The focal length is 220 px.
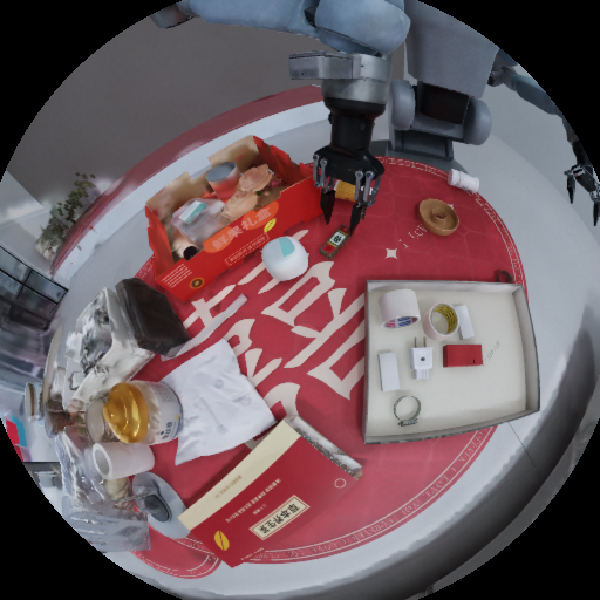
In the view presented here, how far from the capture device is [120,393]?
0.713ft

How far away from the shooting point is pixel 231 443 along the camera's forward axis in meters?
0.26

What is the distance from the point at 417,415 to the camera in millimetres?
229

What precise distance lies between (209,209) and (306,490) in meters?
0.48

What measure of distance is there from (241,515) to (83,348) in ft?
1.32

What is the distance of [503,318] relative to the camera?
25.7 cm

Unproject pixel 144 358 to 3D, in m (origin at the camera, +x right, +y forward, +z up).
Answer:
(-0.276, 0.319, -0.103)

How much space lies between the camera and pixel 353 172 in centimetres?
23.5

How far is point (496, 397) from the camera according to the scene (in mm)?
217

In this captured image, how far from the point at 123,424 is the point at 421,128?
2.808 ft

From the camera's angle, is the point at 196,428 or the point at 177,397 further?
the point at 177,397

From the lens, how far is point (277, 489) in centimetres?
21.2

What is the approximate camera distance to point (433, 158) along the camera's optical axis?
0.54 m

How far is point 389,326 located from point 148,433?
37.0 centimetres

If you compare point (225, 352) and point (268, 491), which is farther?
point (225, 352)

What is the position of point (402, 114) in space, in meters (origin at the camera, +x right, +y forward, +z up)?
(0.241, 0.353, 0.437)

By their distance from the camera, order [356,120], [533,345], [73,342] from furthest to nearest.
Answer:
[73,342]
[533,345]
[356,120]

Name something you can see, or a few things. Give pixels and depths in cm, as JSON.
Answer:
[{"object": "white cloth", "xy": [209, 403], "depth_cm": 28.8}, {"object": "jar", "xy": [159, 410], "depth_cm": 24.4}, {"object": "small patterned box", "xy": [341, 237], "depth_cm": 35.0}, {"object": "grey stand", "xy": [152, 503], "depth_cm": 21.5}, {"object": "flat red box", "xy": [301, 492], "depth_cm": 20.6}]
